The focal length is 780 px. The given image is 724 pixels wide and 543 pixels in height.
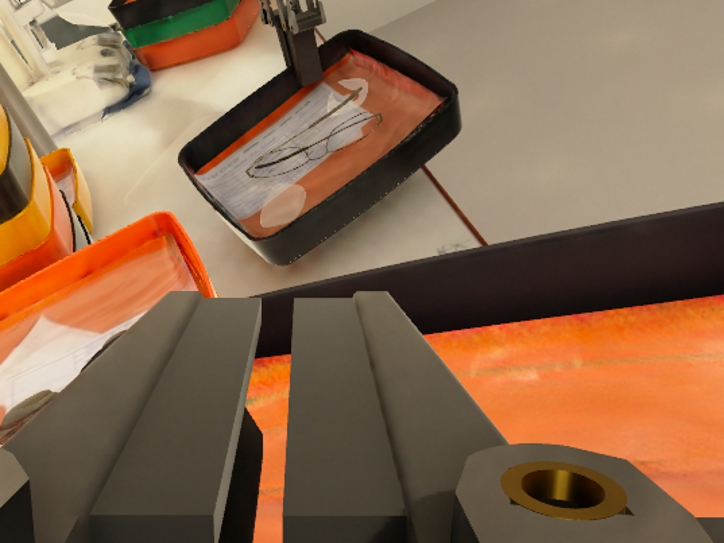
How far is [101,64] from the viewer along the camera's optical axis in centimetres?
110.5

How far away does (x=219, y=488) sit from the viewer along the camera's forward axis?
0.165 feet

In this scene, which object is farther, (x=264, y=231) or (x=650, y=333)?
(x=264, y=231)

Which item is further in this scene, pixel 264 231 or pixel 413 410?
pixel 264 231

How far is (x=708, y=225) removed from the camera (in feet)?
0.602

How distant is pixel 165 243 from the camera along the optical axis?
25.09 inches

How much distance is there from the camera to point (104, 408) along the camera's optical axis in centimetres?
6.0

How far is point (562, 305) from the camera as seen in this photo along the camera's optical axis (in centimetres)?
20.2

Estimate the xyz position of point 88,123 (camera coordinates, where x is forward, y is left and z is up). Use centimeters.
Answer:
(111.3, 39.8, 21.6)

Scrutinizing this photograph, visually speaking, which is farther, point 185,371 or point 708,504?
point 708,504

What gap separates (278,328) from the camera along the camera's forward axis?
0.218m

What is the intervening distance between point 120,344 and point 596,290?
0.482 ft

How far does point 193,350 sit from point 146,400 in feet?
0.046

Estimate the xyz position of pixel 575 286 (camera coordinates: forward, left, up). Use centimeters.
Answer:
(19.9, -5.2, -0.4)

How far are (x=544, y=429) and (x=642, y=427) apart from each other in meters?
0.022

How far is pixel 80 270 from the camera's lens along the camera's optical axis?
62.9cm

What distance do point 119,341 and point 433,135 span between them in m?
0.612
